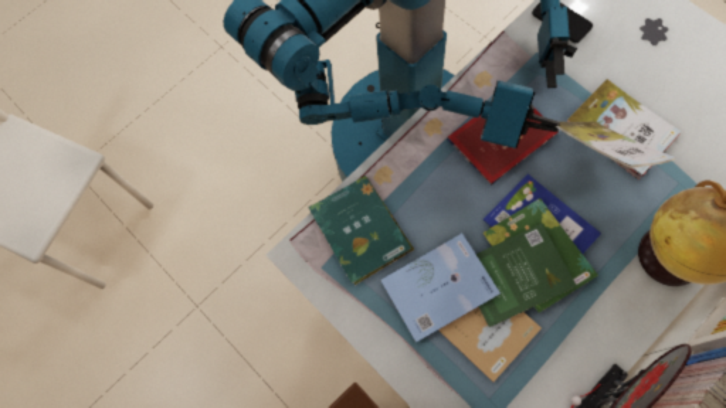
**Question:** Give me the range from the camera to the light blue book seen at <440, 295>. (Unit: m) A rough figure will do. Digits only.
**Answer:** 1.4

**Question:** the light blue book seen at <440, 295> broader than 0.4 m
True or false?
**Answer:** false

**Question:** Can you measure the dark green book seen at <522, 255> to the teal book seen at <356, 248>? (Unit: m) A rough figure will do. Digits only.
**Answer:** 0.4

